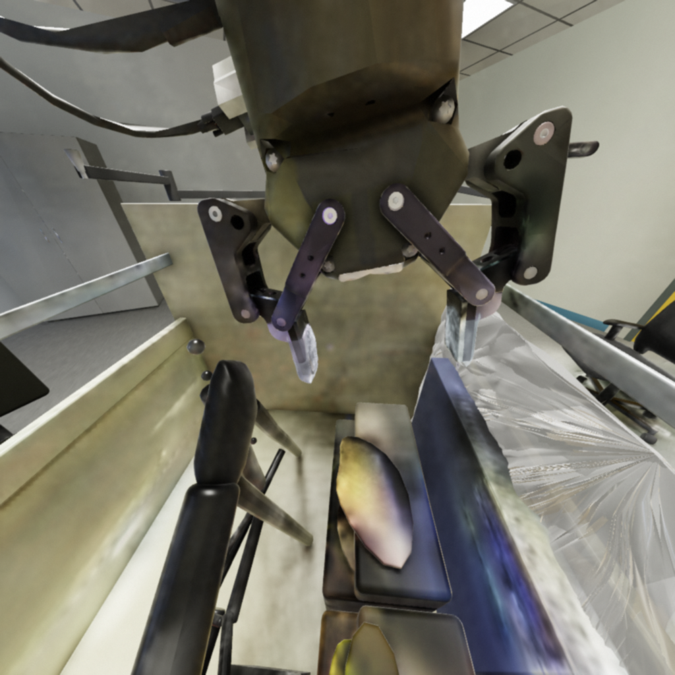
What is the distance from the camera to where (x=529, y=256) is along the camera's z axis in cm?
9.0

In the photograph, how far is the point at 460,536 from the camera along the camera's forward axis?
154 millimetres

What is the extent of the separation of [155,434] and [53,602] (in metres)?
0.12

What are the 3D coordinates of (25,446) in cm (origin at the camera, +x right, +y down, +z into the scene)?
(-20.2, 7.0, 14.1)

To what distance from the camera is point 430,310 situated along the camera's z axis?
0.819 ft

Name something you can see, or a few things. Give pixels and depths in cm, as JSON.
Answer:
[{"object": "small black tripod", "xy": [212, 505], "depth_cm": 6.8}]

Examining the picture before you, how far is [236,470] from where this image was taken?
0.08 metres

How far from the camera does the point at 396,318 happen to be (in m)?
0.26

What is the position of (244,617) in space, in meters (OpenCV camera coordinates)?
(-0.079, 0.238, 0.186)

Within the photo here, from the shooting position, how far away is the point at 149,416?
0.758ft

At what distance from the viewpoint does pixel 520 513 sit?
0.11 metres

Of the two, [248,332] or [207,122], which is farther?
[248,332]

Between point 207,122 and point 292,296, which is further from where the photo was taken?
point 207,122

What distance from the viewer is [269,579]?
20.4cm

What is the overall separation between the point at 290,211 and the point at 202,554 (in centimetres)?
12.2

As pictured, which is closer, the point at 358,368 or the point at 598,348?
the point at 598,348

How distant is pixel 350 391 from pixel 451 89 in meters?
0.31

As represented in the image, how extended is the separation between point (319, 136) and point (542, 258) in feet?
0.33
